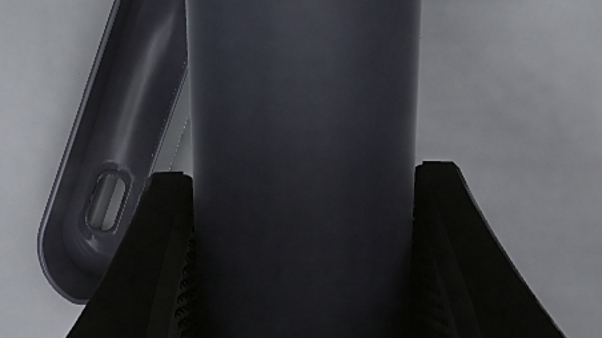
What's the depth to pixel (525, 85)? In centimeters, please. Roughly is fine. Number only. 33
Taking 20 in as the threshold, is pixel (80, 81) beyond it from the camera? No.
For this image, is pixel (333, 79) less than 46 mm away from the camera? No.
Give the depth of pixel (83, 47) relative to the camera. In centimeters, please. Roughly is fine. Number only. 35
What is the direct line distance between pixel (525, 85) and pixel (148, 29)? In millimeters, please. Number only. 125
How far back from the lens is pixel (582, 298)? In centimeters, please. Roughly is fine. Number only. 33
